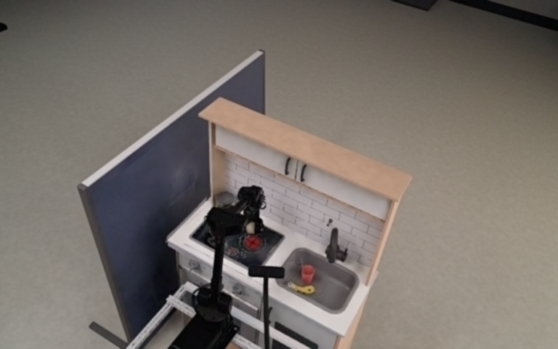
the point at [250, 271] camera distance	123 cm
farther target (the point at [309, 112], the point at [517, 259])	the point at [309, 112]
which nearer the point at [36, 259] vs the point at [219, 264]	the point at [219, 264]
closer to viewer the point at [268, 251] vs the point at [415, 241]	the point at [268, 251]
